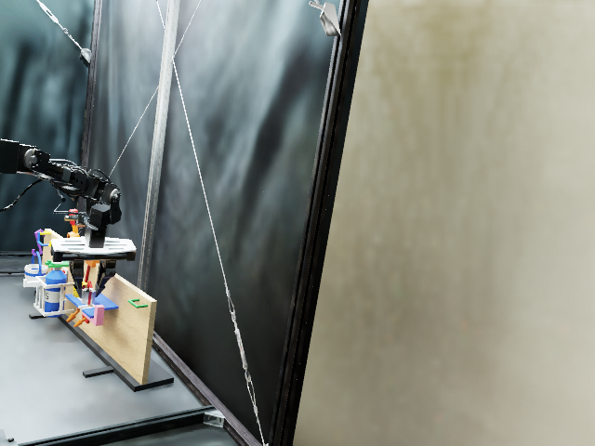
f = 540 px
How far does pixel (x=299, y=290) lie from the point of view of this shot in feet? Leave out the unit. 2.5
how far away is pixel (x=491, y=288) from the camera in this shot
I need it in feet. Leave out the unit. 4.6
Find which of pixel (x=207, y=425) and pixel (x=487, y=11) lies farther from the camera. pixel (x=487, y=11)
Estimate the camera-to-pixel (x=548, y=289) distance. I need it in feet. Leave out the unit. 4.2
